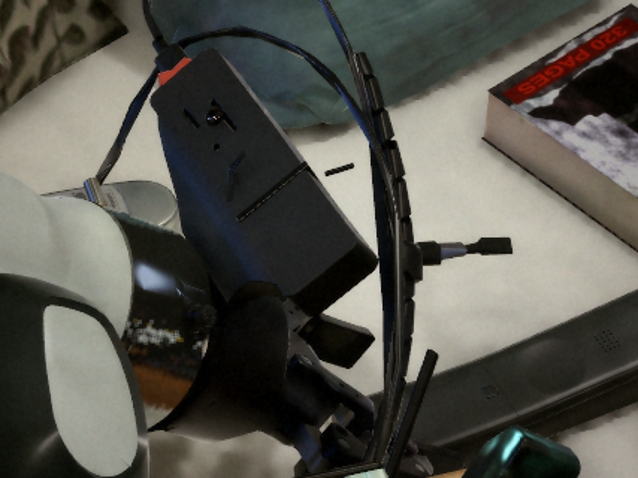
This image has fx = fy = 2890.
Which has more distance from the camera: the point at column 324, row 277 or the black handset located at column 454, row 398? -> black handset located at column 454, row 398
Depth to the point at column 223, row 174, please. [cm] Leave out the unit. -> 116.4
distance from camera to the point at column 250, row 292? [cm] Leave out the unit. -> 114.5
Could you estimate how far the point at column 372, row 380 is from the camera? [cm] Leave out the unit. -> 135.1
